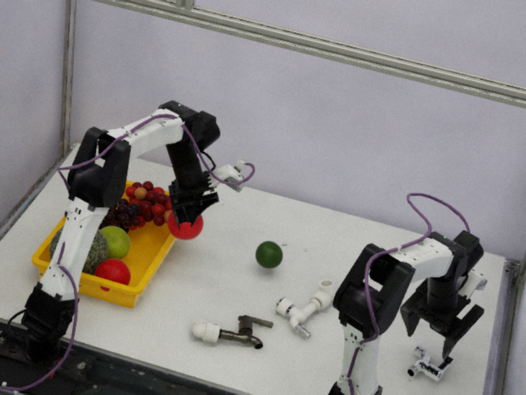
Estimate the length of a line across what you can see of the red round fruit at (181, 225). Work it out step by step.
Physical size ~ 7.5 cm
Opposite edges: (167, 223), (202, 228)
Size in the image = sqrt((202 - 167)**2 + (228 - 223)**2) = 35 px
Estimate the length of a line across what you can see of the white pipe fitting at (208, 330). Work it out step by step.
Physical size ~ 6.3 cm
Opposite edges: (190, 324), (218, 334)
Size in the image = sqrt((218 - 190)**2 + (334 - 324)**2) = 30 px
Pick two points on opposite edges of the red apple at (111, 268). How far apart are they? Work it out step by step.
Physical size ~ 6.9 cm
Opposite edges: (98, 265), (130, 274)
Size in the image = sqrt((130 - 98)**2 + (274 - 265)**2) = 33 px
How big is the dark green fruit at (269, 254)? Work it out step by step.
Physical size ~ 6.1 cm
Opposite edges: (269, 241), (269, 269)
Size in the image = 269 - 241 = 28 px
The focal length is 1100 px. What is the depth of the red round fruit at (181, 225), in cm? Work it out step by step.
Distance = focal length * physical size / size in the image = 1100 * 7.5 / 35 = 235.7 cm
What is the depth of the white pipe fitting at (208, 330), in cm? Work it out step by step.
Distance = focal length * physical size / size in the image = 1100 * 6.3 / 30 = 231.0 cm
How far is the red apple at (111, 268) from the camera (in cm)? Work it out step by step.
Distance = focal length * physical size / size in the image = 1100 * 6.9 / 33 = 230.0 cm
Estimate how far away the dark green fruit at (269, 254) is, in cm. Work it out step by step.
Distance = focal length * physical size / size in the image = 1100 * 6.1 / 28 = 239.6 cm
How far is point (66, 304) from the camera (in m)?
2.092
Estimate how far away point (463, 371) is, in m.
2.296
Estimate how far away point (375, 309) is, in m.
1.801
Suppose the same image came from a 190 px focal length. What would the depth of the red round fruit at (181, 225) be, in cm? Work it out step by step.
Distance = focal length * physical size / size in the image = 190 * 7.5 / 35 = 40.7 cm
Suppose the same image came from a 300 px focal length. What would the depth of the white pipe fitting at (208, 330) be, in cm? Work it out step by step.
Distance = focal length * physical size / size in the image = 300 * 6.3 / 30 = 63.0 cm
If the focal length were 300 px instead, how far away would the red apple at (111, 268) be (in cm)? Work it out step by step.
Distance = focal length * physical size / size in the image = 300 * 6.9 / 33 = 62.7 cm
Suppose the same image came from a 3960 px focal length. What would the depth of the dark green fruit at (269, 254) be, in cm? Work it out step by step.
Distance = focal length * physical size / size in the image = 3960 * 6.1 / 28 = 862.7 cm
